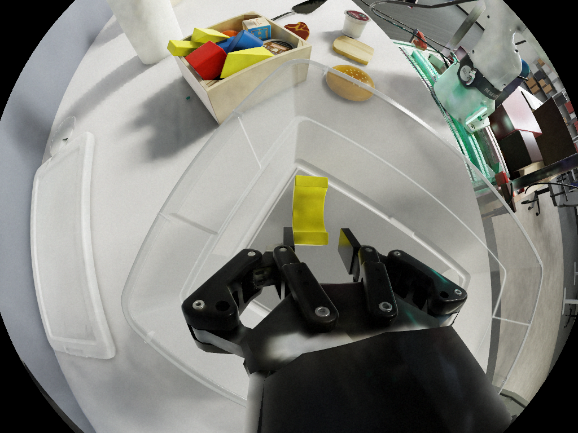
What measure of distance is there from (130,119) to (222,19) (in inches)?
10.84

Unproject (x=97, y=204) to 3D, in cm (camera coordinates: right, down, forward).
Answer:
(-25.5, -1.5, 19.7)

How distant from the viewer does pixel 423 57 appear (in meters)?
0.408

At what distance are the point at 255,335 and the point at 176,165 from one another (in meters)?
0.213

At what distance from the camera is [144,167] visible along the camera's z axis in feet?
0.689

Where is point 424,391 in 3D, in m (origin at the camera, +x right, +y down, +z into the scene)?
(0.023, 0.030, 0.021)

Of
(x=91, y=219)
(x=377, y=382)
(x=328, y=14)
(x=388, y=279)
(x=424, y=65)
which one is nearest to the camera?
(x=377, y=382)

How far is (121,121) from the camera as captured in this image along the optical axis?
220 mm

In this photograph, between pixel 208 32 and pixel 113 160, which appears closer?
pixel 208 32

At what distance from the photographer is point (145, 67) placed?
24.2 cm

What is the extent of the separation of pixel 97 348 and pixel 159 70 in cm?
42.3

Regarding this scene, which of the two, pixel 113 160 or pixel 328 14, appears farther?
pixel 328 14

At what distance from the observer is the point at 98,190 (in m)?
0.201

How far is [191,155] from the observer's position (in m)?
0.215

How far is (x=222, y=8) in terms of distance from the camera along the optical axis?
28.2cm

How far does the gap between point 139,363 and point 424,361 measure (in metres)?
0.297

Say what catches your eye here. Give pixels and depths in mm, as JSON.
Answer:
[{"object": "wooden toy bread slice", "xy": [350, 51], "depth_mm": 253}, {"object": "yellow wedge", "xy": [254, 54], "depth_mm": 161}, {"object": "yellow arch block", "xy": [310, 195], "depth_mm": 194}, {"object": "clear plastic lid", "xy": [71, 289], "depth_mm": 164}, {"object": "red block", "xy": [198, 59], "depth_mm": 150}]

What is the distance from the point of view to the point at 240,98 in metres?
0.203
